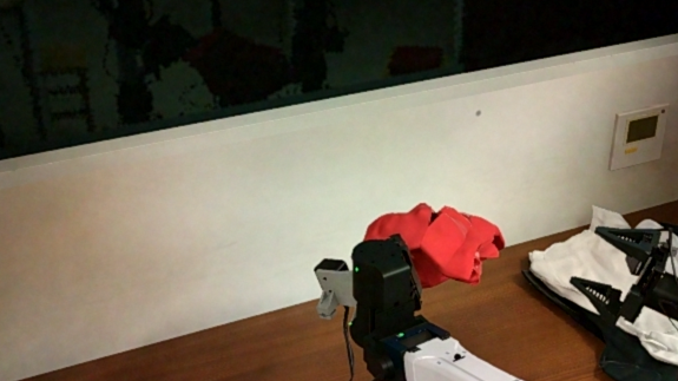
[request] How far back from the lens is pixel [211, 294]? Measure in metres. Leave out the unit.
[reply] 1.65
[request] In the actual world, pixel [324, 339] is how far from pixel [530, 129]? Measure in metres. Leave out the unit.
[reply] 0.58
[request] Distance of pixel [324, 339] from the lens? Measure in metres. Leave out the unit.
[reply] 1.65
[request] What is the distance between the camera and pixel [669, 89]? Measure in metres. Leave out the unit.
[reply] 1.93
